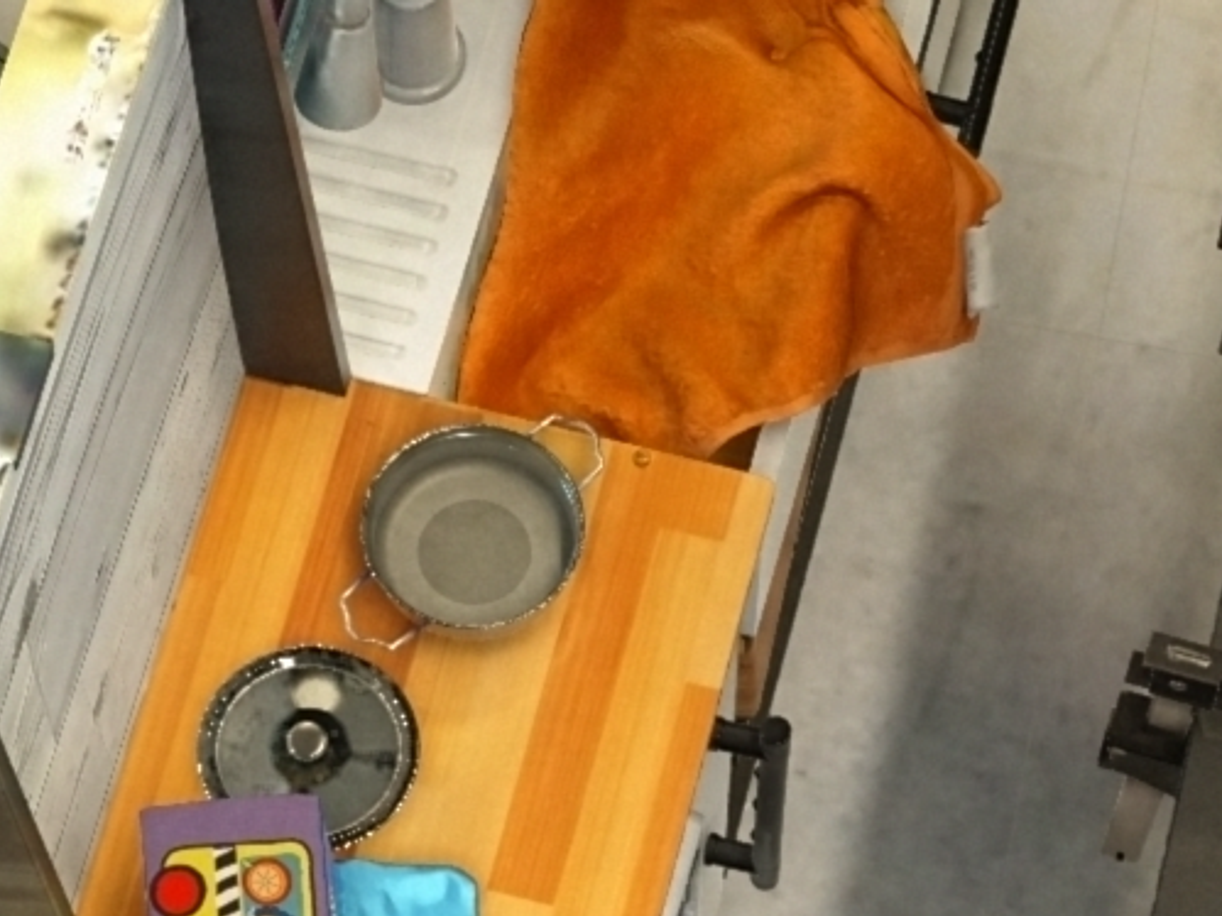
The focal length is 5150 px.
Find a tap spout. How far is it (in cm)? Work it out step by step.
Pixel: (344, 25)
Edge pixels: (301, 66), (377, 66)
Size in the image = 377 - 301 = 76 px
Actual size: about 3.3 cm
Depth = focal length * actual size / size in the image = 5150 * 3.3 / 76 = 223.6 cm
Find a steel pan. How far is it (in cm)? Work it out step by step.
Pixel: (478, 503)
Edge pixels: (362, 505), (577, 559)
Size in the image = sqrt((577 - 362)^2 + (559 - 505)^2) = 222 px
Actual size: about 9.9 cm
Depth = focal length * actual size / size in the image = 5150 * 9.9 / 222 = 229.7 cm
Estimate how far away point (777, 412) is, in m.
2.34
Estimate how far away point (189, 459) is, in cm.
227.1
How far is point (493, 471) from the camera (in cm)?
232.3
